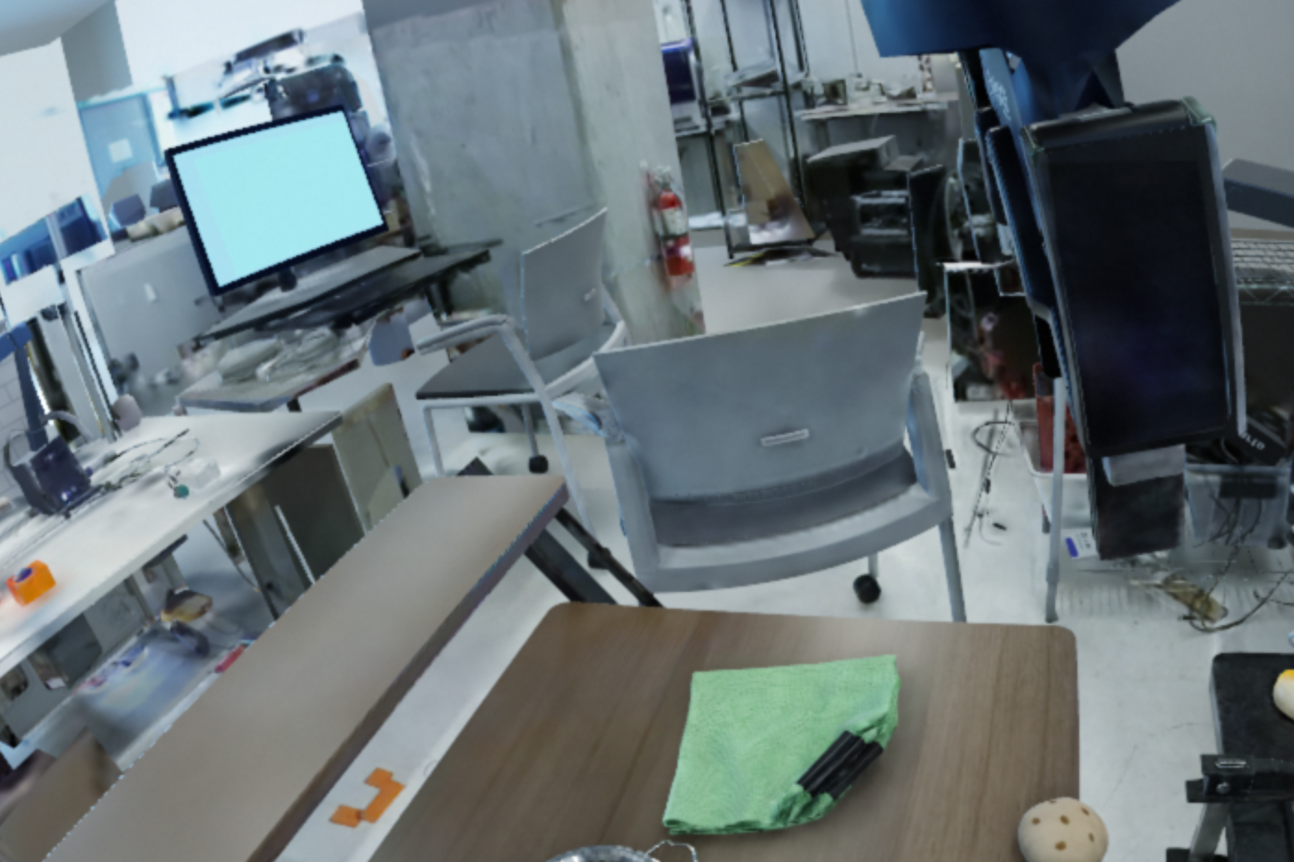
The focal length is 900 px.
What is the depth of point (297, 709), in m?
0.50
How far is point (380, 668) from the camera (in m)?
0.53
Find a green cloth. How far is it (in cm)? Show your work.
Pixel: (763, 731)
Edge pixels: (679, 756), (890, 737)
Span in pixels = √((890 − 679)² + (756 − 737)²) = 212 px
Physical span ≈ 14.0 cm
Distance = focal length × physical span / span in pixels = 900 × 14.0 / 212 = 59.4 cm
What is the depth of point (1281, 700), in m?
0.51
